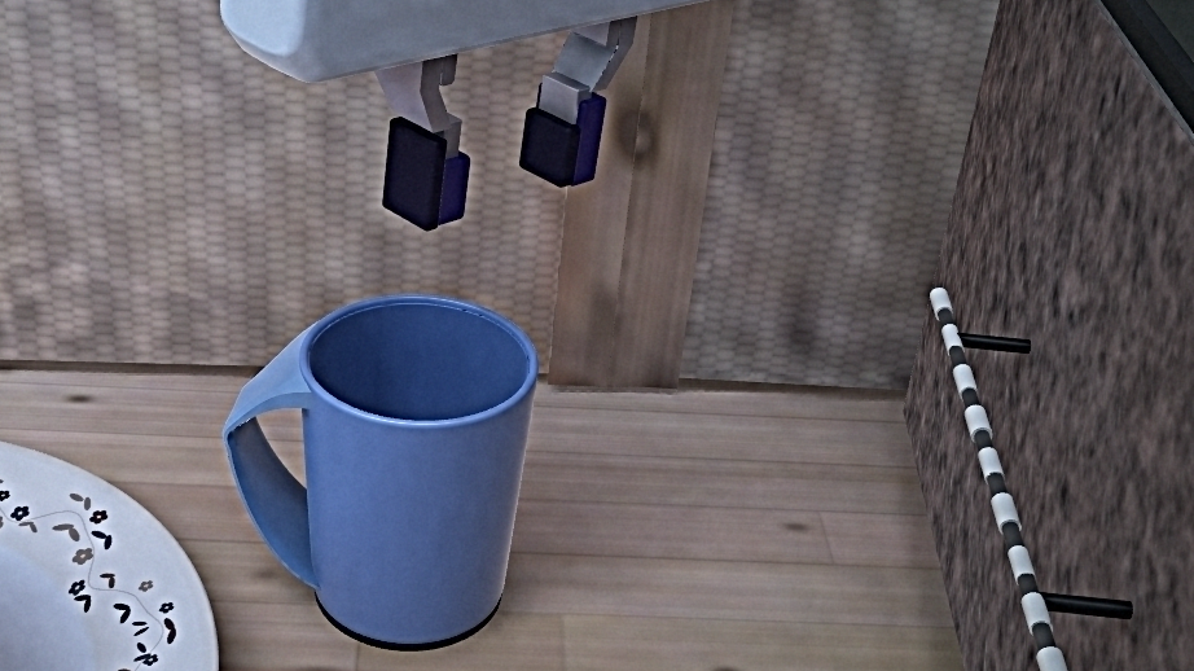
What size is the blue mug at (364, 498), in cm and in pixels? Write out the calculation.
Actual size ≈ 12.0 cm
Opposite edges: (343, 633), (397, 295)
Apparent size = √((397 − 343)² + (633 − 295)²) = 342 px
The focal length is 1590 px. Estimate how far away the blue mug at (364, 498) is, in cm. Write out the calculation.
Depth = focal length × actual size ÷ apparent size = 1590 × 12.0 ÷ 342 = 55.8 cm
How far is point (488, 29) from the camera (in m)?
0.46
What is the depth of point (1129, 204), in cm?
40.4
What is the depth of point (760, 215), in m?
0.66
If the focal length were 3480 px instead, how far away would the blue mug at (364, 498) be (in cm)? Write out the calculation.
Depth = focal length × actual size ÷ apparent size = 3480 × 12.0 ÷ 342 = 122.1 cm
